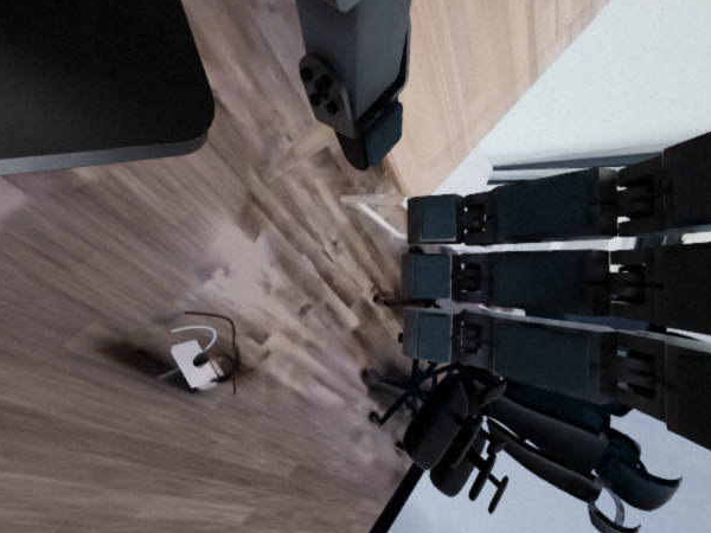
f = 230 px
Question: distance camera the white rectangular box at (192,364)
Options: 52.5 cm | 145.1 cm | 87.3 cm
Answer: 87.3 cm

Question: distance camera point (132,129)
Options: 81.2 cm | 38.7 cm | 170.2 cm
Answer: 38.7 cm

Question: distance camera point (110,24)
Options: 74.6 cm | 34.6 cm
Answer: 34.6 cm

